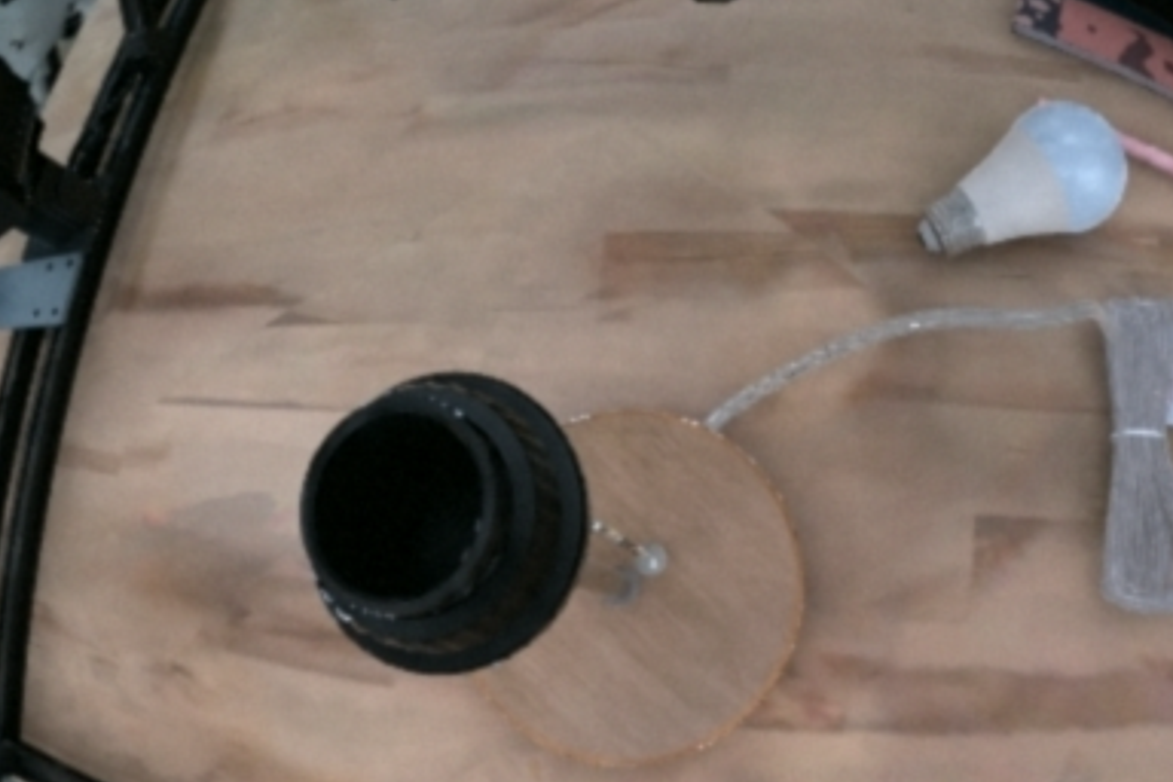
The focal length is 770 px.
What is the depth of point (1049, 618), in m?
0.263
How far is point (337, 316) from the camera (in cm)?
40.2
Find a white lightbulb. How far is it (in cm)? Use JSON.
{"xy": [1000, 200], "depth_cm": 27.7}
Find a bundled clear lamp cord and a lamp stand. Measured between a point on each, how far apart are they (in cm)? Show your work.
Bundled clear lamp cord: pixel (1150, 487), depth ≈ 24.1 cm
Lamp stand: pixel (682, 618), depth ≈ 27.8 cm
Gap in the image plane ≈ 19.7 cm
Depth gap = 27.8 − 24.1 = 3.7 cm
Total distance = √(gap in the image plane² + depth gap²) = √(19.7² + 3.7²) = 20.0 cm
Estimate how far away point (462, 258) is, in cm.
38.8
